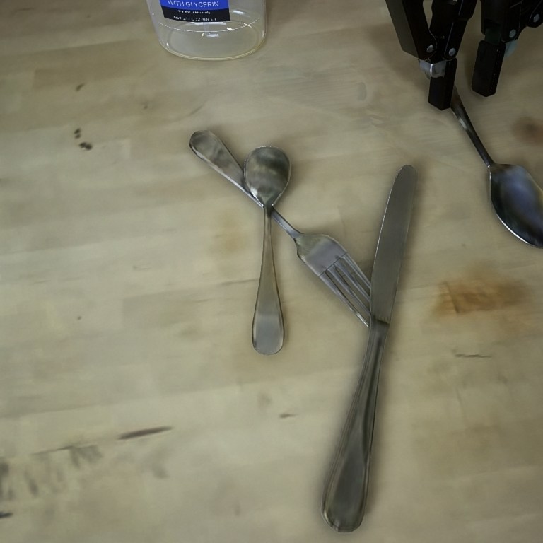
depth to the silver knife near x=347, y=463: 224 mm.
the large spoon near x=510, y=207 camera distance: 282 mm.
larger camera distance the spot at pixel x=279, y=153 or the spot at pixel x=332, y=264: The spot at pixel x=279, y=153.
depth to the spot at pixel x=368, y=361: 246 mm.
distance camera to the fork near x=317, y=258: 266 mm.
